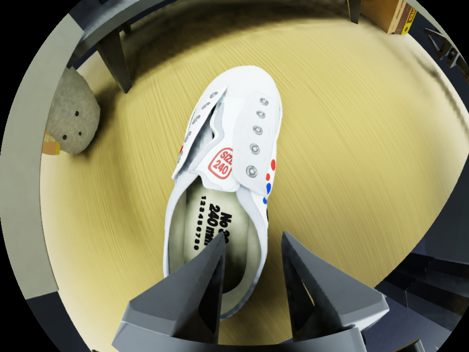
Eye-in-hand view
Getting the fingertips onto the point at (x=296, y=67) requires moving 2.4 in right, 5.5 in up and 6.2 in forward.
The gripper is lined up with the point at (x=198, y=103) once it moves 2.2 in left and 3.4 in up.
The off-center distance of the point at (x=348, y=172) from the gripper centerline is 4.1 in right.
From where the picture was taken, the point at (x=198, y=103) is about 6.3 in away.
Measured in the wrist cam image, the point at (x=348, y=172)'s vertical distance from the end effector's aim line is 0.8 in up.
